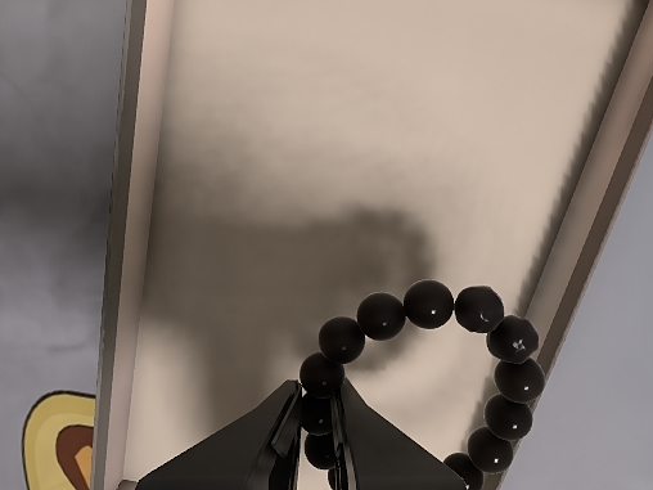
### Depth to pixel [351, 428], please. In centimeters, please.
Looks like 10 centimeters.

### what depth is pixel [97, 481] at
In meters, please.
It's 0.21 meters away.

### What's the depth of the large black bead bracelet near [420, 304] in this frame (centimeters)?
13 centimeters from the camera.

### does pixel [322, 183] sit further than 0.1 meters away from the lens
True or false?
True.

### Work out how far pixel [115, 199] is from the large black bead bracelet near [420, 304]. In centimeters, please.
Around 12 centimeters, point to point.

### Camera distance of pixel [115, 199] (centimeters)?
17 centimeters, roughly.

